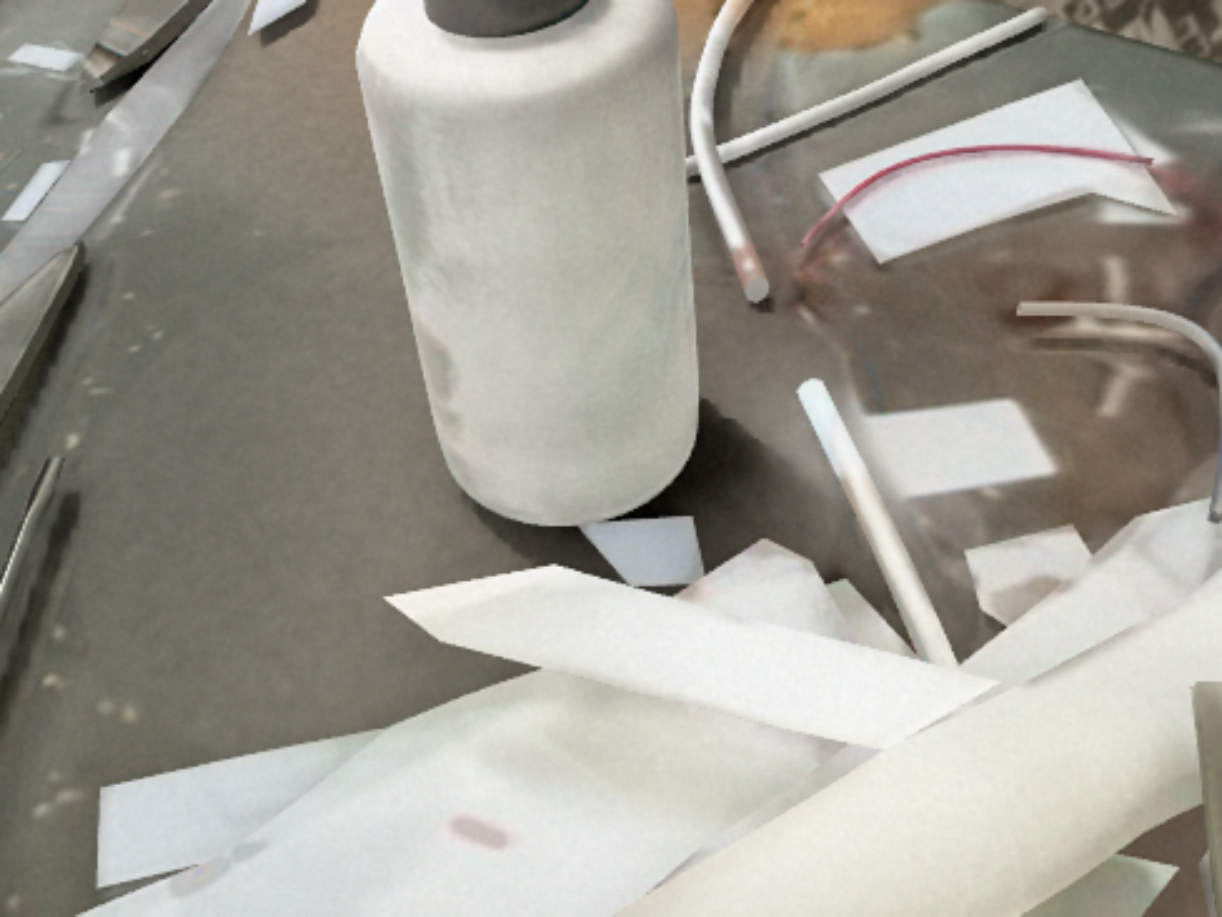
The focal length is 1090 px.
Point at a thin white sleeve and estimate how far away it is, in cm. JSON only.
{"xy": [920, 71], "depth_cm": 34.0}
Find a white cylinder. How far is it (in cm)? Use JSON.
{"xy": [547, 259], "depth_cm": 19.0}
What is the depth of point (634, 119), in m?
0.178
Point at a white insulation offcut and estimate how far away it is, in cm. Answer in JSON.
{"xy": [985, 179], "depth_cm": 30.7}
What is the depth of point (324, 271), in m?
0.320
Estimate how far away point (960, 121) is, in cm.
32.8
